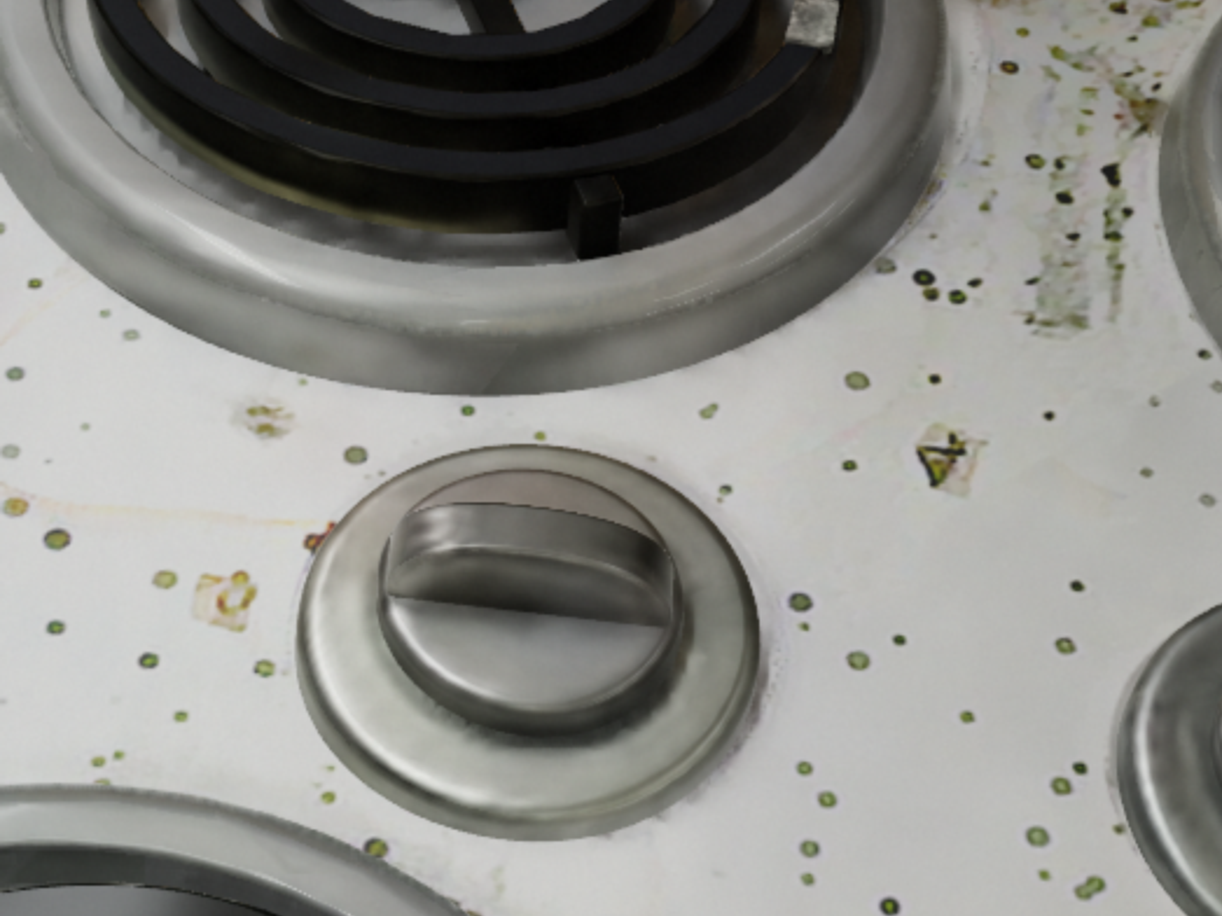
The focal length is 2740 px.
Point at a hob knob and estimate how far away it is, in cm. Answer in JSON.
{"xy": [543, 632], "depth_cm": 30.5}
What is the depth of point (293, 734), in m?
0.307
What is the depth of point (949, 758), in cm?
31.3
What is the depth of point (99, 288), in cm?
34.7
